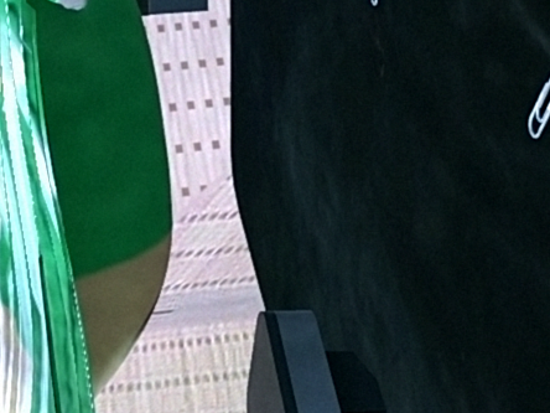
camera-to-spot at pixel (466, 300) distance ... 425 mm
the spot at pixel (546, 318) or the spot at pixel (217, 63) farther away ... the spot at pixel (217, 63)
line length the spot at pixel (211, 226) to the spot at pixel (546, 318) ... 998 mm
